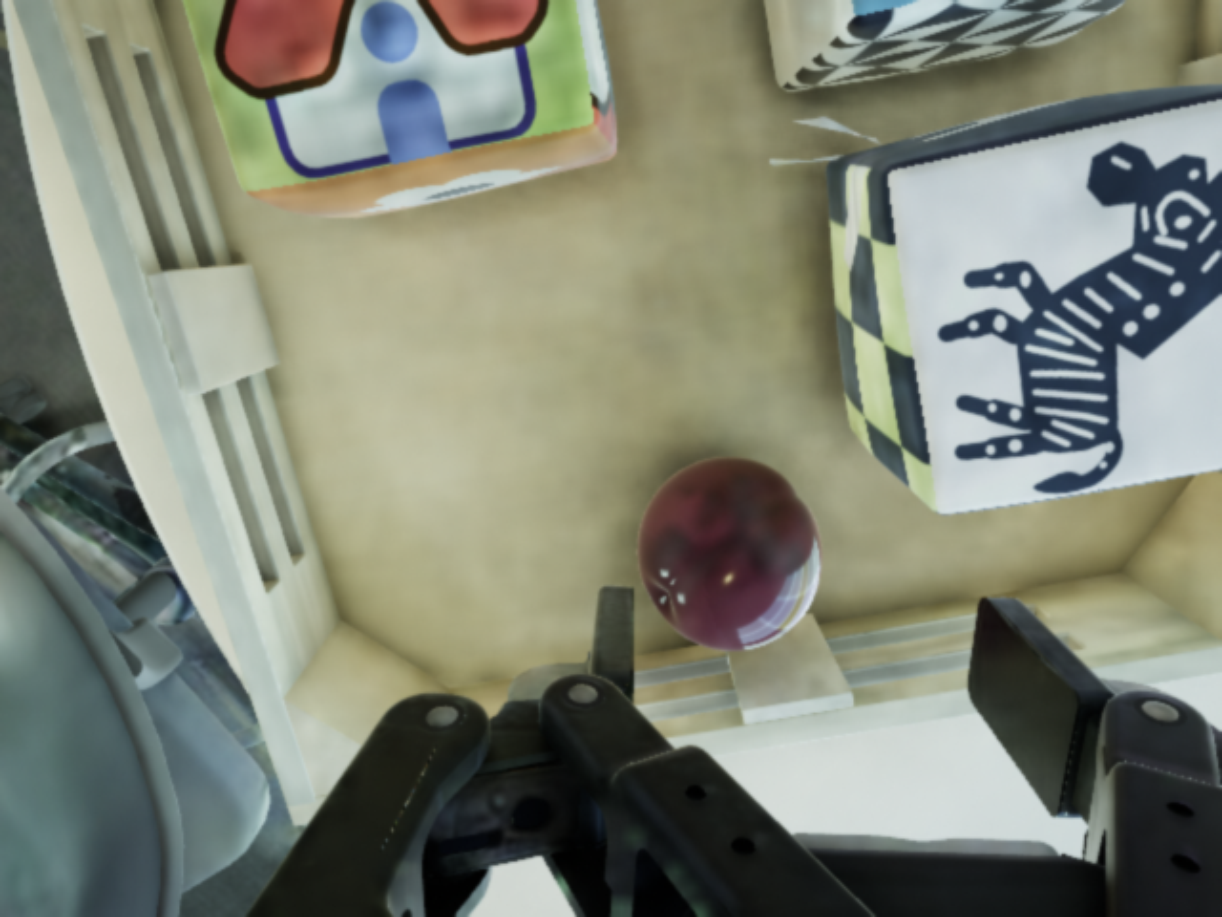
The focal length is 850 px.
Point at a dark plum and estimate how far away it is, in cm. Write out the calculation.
Pixel: (751, 522)
Edges: (686, 466), (773, 639)
Apparent size = √((773 − 686)² + (639 − 466)²) = 194 px
Physical size ≈ 5.4 cm
Depth = focal length × physical size ÷ apparent size = 850 × 5.4 ÷ 194 = 23.7 cm
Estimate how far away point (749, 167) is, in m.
0.245
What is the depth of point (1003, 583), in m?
0.277
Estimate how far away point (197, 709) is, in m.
0.876
